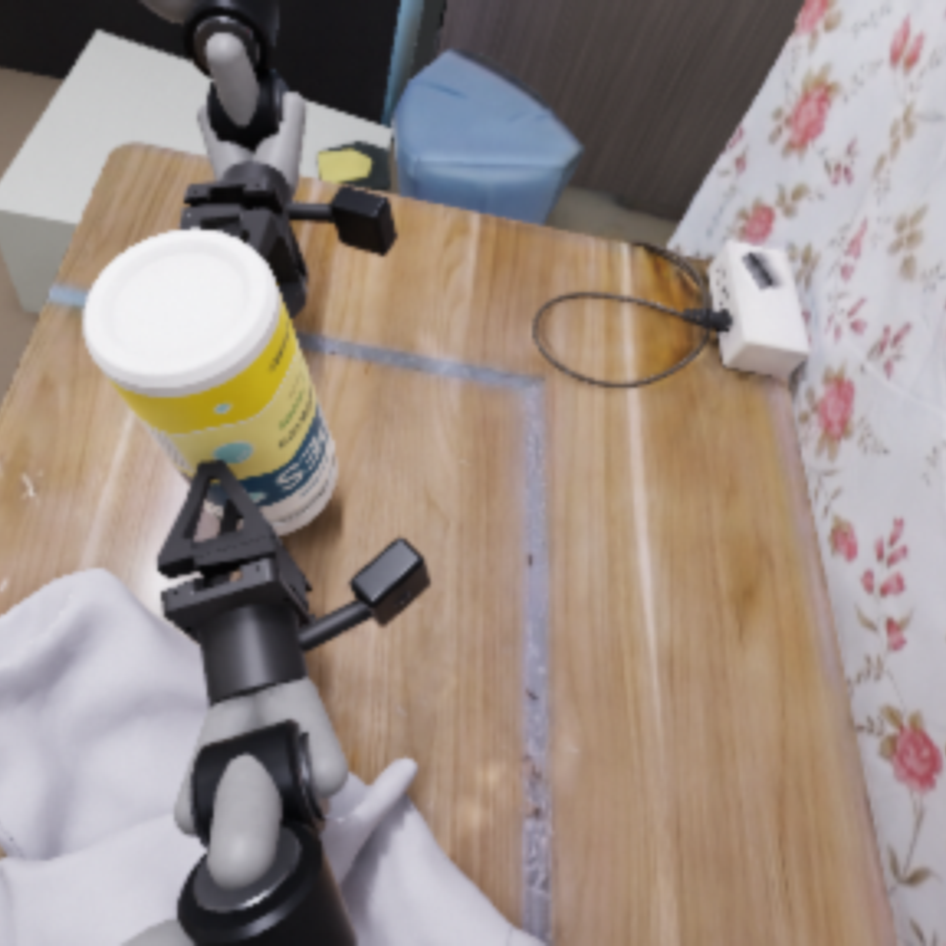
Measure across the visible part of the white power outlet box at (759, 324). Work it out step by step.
Physical size ≈ 14.9 cm
Endpoints: (746, 243), (769, 377)
Apparent size = √((769 - 746)² + (377 - 243)²) = 136 px
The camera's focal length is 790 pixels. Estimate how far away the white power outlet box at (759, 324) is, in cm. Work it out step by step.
Distance = focal length · physical size / apparent size = 790 · 14.9 / 136 = 86.6 cm
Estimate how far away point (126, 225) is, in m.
0.761
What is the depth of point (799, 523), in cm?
73.0
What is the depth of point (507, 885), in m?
0.538
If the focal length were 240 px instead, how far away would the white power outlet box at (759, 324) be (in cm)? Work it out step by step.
Distance = focal length · physical size / apparent size = 240 · 14.9 / 136 = 26.3 cm
